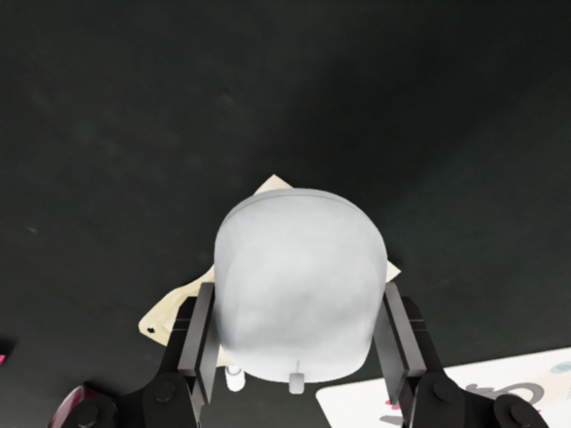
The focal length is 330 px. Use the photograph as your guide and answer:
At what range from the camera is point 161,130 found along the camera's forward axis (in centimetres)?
17.6

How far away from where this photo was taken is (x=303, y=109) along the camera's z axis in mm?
170

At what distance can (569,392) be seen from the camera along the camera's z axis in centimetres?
33.2

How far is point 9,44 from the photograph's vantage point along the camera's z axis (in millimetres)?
152

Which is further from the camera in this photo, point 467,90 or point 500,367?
point 500,367

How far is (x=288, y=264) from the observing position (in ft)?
0.30

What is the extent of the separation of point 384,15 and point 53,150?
18.3 cm

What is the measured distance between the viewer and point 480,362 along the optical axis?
0.30m

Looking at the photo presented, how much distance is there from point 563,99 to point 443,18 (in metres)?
0.08

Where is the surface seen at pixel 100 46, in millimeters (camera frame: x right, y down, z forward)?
(-85, -77, 153)

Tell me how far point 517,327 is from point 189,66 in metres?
0.31

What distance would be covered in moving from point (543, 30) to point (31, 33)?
0.23 metres

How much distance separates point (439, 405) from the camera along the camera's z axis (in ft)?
0.29

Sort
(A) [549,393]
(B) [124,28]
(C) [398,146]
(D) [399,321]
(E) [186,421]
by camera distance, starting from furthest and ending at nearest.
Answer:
(A) [549,393] → (C) [398,146] → (B) [124,28] → (D) [399,321] → (E) [186,421]

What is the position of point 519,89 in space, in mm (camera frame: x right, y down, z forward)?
(117, -62, 165)

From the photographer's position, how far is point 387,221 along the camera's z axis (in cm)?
21.2

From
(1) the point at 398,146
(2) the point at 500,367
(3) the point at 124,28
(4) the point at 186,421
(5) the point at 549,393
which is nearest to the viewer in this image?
(4) the point at 186,421

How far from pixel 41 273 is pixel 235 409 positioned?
236mm

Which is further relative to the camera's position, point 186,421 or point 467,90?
point 467,90

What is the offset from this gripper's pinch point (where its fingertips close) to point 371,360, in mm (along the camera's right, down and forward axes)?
(73, 99, 168)

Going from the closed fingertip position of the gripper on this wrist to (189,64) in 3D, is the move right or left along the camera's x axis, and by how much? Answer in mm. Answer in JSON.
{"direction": "left", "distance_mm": 50}

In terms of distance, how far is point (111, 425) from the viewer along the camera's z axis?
8.6 cm

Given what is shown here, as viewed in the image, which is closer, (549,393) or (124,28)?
(124,28)

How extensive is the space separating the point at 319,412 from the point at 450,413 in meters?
0.32

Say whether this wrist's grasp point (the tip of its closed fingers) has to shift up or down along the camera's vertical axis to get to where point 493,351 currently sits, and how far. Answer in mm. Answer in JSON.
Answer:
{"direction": "down", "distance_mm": 87}

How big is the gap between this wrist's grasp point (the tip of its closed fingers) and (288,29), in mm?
119

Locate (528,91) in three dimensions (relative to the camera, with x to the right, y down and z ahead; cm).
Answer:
(12.1, -6.2, 16.6)
